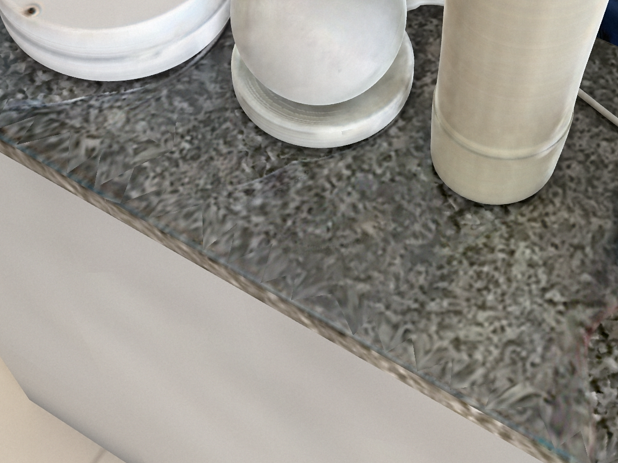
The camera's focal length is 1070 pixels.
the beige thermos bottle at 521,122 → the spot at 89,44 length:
256 millimeters.
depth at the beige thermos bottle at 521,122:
532 millimeters.
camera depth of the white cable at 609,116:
633 millimeters.
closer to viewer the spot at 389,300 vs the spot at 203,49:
The spot at 389,300.
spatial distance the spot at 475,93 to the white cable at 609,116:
145 millimeters.
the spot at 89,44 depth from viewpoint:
622 millimeters.
